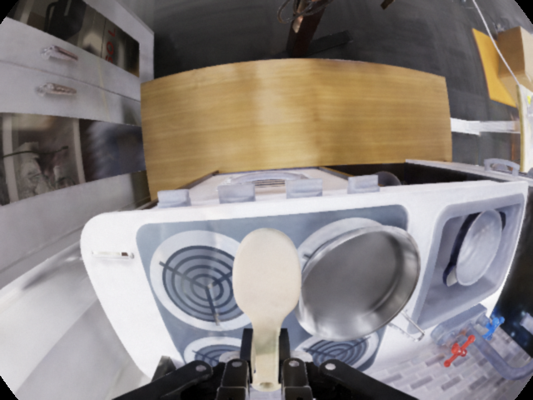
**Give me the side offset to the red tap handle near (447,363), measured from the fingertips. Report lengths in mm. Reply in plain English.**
Roughly 253 millimeters right for the red tap handle near (447,363).

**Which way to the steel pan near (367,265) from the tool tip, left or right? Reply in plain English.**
The steel pan near (367,265)? right.

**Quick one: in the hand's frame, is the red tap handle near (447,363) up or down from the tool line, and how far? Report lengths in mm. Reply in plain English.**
The up/down move of the end effector in its own frame that lines it up with the red tap handle near (447,363) is 127 millimeters down.

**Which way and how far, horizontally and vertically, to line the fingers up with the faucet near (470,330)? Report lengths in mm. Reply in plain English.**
The offset is 310 millimeters right and 96 millimeters down.

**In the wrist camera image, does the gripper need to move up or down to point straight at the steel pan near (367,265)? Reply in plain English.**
Up, as the camera sees it.

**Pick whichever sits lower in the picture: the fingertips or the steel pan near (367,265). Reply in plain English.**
In the picture, the fingertips appear lower than the steel pan near (367,265).

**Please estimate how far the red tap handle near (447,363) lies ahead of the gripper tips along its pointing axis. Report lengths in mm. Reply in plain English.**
Roughly 37 millimeters.

